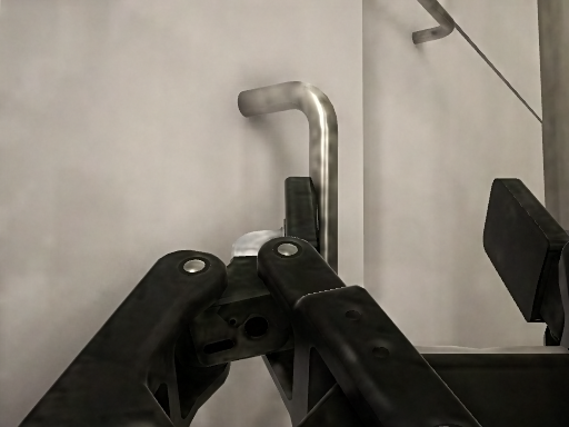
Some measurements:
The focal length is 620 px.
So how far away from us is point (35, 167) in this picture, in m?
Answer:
Point (35, 167) sits about 0.122 m away.
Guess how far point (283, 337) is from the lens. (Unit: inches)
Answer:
About 5.0 in from the camera.
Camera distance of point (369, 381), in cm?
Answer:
Its depth is about 8.4 cm.
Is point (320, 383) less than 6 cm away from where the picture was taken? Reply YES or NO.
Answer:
NO
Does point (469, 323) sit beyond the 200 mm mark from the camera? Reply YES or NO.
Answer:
YES
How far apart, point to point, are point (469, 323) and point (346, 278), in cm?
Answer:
26.8 cm
